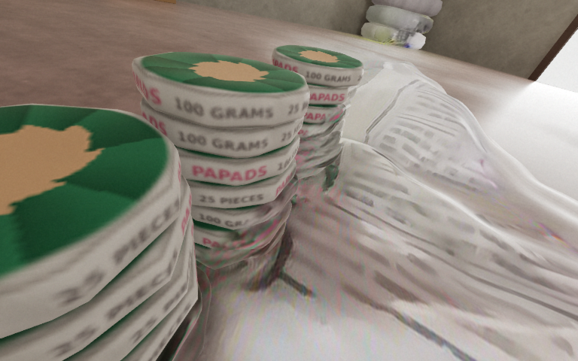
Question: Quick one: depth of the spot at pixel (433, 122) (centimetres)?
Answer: 32.6

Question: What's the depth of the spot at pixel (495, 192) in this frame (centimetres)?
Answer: 28.6

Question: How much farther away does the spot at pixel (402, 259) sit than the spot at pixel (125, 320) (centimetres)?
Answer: 11.8

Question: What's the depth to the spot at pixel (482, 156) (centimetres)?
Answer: 31.2

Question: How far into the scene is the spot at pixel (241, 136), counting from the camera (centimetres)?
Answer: 10.4

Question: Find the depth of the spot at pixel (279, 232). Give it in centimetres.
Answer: 17.3

